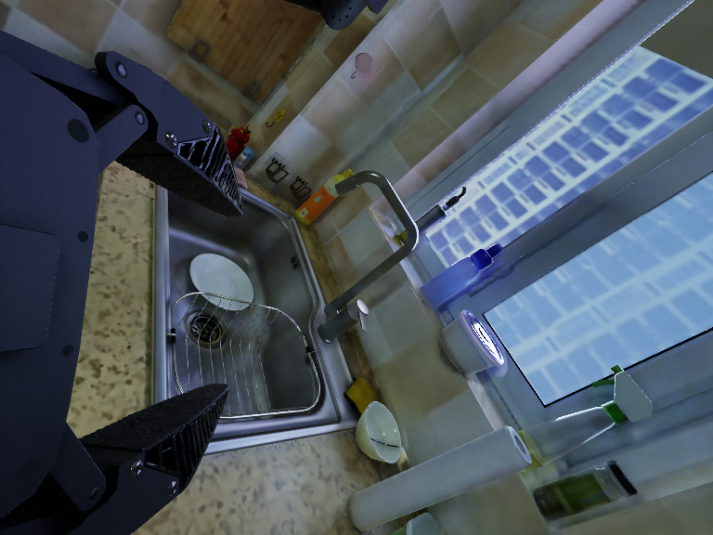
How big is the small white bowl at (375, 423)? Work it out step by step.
True span ≈ 11.2 cm
Edges: (378, 402), (378, 460)
Apparent span = 460 − 402 = 58 px
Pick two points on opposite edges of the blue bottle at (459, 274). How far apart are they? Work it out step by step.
True span ≈ 22.5 cm
Edges: (423, 300), (501, 246)
Apparent span = √((501 − 423)² + (300 − 246)²) = 95 px
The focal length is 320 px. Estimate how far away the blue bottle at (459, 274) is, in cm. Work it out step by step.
Depth = focal length × true span / apparent span = 320 × 22.5 / 95 = 75.8 cm
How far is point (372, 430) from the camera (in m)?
0.679
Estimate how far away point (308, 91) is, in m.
0.907
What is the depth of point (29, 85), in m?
0.057
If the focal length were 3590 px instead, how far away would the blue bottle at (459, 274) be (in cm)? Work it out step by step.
Depth = focal length × true span / apparent span = 3590 × 22.5 / 95 = 850.3 cm
